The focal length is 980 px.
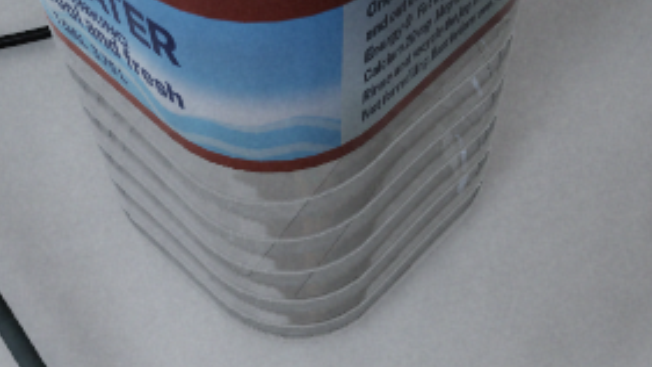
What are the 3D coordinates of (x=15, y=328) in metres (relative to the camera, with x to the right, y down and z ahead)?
(-0.108, 0.050, 0.346)

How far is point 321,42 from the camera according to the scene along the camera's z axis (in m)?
0.216

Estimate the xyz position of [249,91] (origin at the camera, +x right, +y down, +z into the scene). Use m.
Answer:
(-0.018, -0.022, 0.228)

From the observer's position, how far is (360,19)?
216 millimetres

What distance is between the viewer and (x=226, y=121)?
0.241 metres

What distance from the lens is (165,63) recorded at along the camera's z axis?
0.757 feet

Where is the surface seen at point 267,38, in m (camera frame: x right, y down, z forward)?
(-0.013, -0.032, 0.210)

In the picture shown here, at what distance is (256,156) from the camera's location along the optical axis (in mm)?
253

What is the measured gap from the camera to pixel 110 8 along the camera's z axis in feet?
0.764

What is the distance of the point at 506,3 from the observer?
0.921 feet

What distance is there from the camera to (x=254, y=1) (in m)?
0.200

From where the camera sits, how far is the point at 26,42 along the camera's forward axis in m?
0.449
